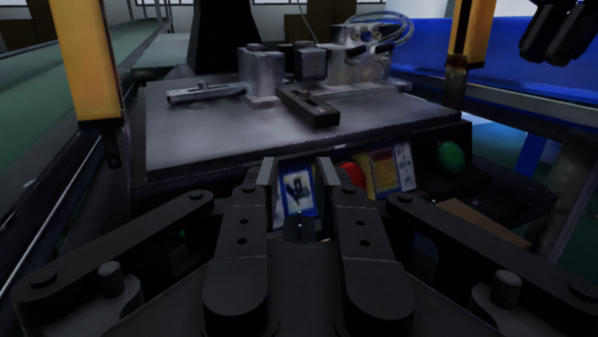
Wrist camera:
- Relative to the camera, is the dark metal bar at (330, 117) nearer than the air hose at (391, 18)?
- Yes.
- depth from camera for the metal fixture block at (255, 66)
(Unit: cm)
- Looks like 36.5 centimeters.
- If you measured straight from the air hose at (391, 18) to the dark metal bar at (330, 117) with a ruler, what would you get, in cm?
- Somewhere around 30.9 centimeters.
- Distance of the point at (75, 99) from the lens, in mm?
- About 213 millimeters from the camera.
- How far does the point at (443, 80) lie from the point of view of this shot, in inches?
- 20.7 inches.
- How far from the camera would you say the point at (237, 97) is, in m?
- It's about 0.419 meters away.
